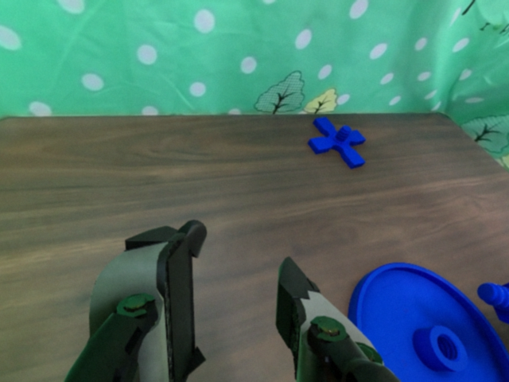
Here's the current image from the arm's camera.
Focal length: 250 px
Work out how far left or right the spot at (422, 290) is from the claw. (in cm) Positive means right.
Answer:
25.4
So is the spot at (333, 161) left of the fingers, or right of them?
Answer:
right
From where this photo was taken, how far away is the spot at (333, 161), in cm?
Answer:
46.5
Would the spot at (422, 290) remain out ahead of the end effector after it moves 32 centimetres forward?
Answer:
no
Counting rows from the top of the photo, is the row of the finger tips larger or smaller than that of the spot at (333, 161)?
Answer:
larger
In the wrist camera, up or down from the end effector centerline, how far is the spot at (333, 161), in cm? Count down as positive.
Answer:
-1.1
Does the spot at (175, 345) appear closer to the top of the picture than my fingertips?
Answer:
no
